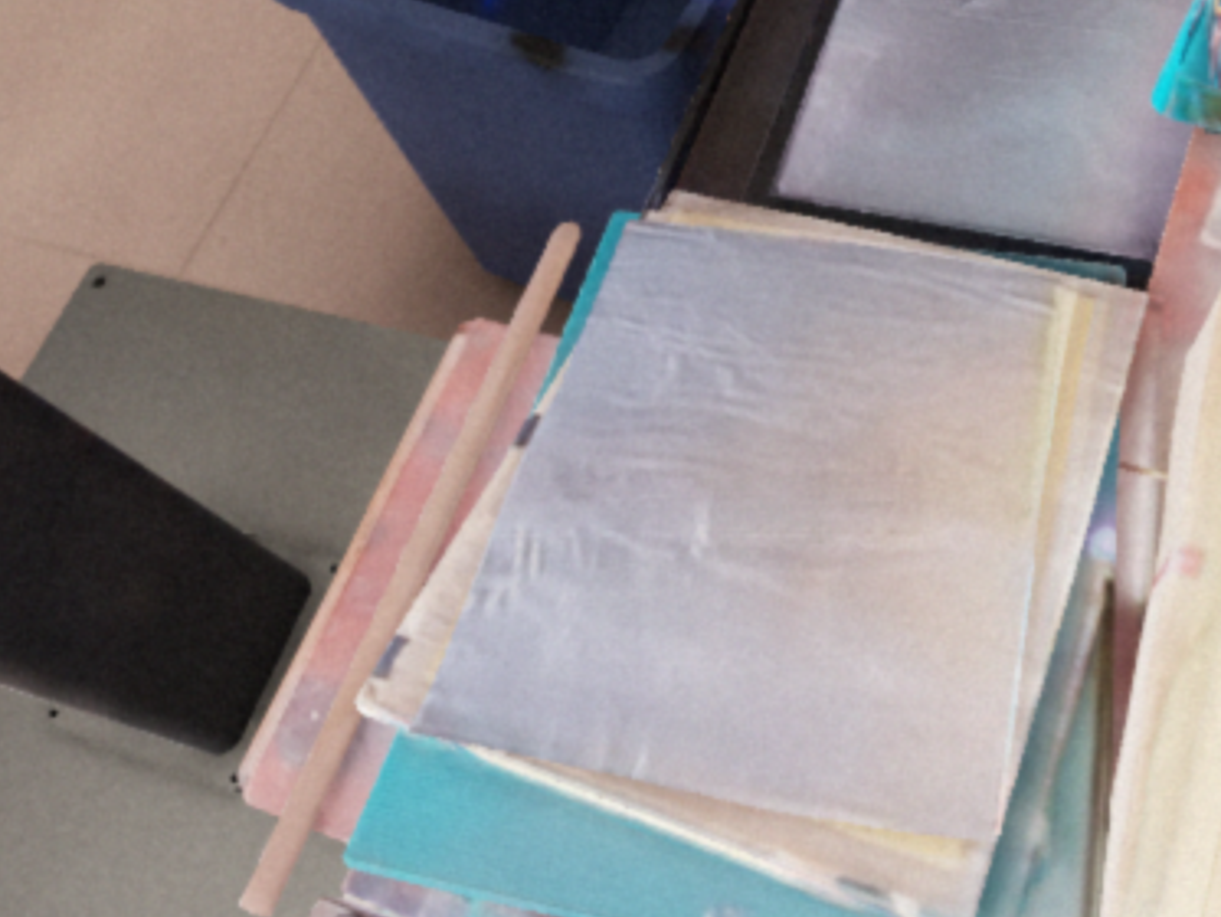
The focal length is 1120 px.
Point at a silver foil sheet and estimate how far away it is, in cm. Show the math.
Pixel: (698, 587)
Edge pixels: (514, 476), (1030, 562)
Size in the image = sqrt((1030 - 514)^2 + (562 - 476)^2) = 523 px
Physical size ≈ 19.8 cm
Distance from the camera = focal length * physical size / size in the image = 1120 * 19.8 / 523 = 42.4 cm
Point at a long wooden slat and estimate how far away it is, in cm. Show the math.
Pixel: (315, 767)
Edge pixels: (253, 913), (572, 223)
Size in the image = sqrt((572 - 253)^2 + (913 - 223)^2) = 760 px
Physical size ≈ 32.9 cm
Distance from the camera = focal length * physical size / size in the image = 1120 * 32.9 / 760 = 48.5 cm
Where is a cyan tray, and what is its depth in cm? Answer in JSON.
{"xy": [1186, 93], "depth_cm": 48.2}
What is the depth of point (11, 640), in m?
0.58
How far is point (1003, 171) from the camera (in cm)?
54.1
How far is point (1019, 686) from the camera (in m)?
0.38
